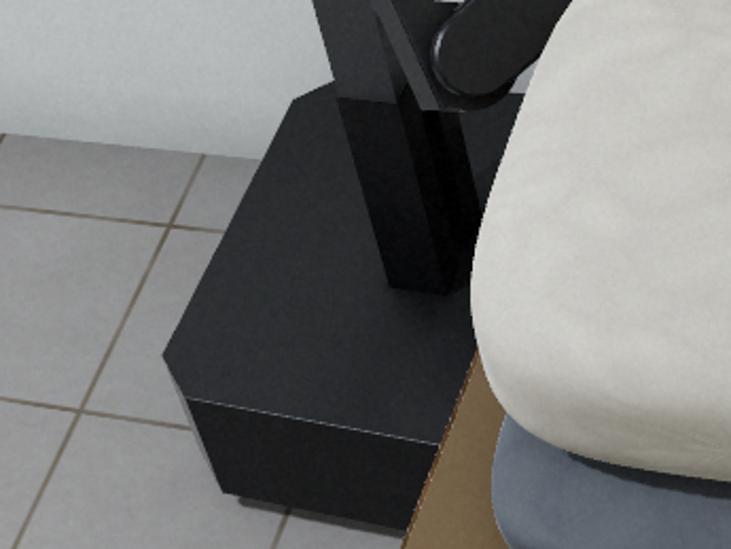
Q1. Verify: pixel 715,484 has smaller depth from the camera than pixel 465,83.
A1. yes

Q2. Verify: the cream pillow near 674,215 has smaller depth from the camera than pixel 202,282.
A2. yes

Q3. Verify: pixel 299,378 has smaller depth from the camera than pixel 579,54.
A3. no

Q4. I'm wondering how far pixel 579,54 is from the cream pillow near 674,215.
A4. 22 centimetres

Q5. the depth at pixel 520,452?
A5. 189 centimetres

